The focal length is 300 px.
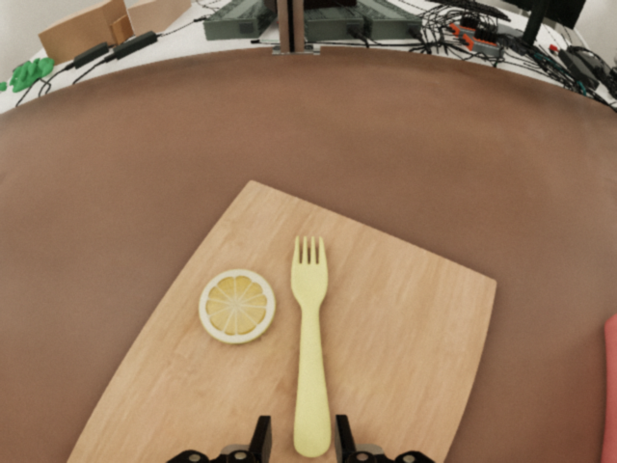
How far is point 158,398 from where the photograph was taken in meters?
0.171

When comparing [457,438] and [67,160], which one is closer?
[457,438]

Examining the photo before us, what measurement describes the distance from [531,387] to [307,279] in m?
0.214

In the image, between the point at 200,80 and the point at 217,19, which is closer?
the point at 200,80

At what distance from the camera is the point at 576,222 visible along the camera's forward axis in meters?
0.265

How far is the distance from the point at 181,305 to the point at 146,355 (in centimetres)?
4.9

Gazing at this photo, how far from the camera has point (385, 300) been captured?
0.694 feet

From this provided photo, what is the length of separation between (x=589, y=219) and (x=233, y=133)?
46.6 centimetres

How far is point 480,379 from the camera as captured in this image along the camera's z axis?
0.618 ft

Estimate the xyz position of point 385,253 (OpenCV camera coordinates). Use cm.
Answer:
(6.1, 1.7, 23.2)

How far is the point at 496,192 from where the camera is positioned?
0.287m

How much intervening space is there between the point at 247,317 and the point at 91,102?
1.670 feet

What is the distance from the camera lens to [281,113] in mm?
355

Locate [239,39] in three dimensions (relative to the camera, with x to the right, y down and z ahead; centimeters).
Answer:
(-14.2, -39.6, 52.1)

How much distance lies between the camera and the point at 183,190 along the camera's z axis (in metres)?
0.290

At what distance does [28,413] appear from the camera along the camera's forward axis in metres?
0.158

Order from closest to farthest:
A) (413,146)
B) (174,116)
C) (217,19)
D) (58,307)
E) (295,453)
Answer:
(295,453) < (58,307) < (413,146) < (174,116) < (217,19)
